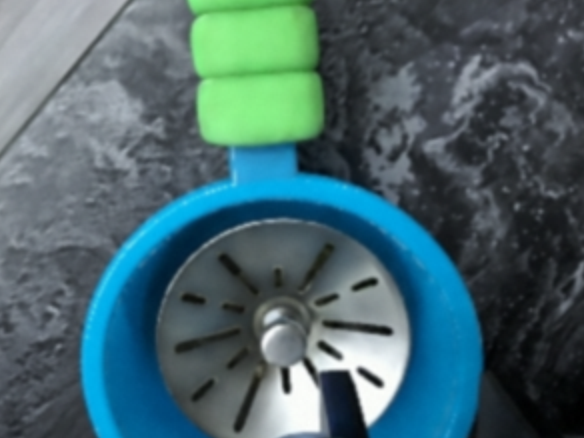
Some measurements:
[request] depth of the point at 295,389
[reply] The depth is 23.7 cm.
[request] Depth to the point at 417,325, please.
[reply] The point at 417,325 sits about 24.1 cm away.
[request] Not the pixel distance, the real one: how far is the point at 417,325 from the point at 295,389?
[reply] 4.8 cm
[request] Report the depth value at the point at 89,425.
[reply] Looks like 25.2 cm.
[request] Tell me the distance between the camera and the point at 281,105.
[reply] It's 17.8 cm away.
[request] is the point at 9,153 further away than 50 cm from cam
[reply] No
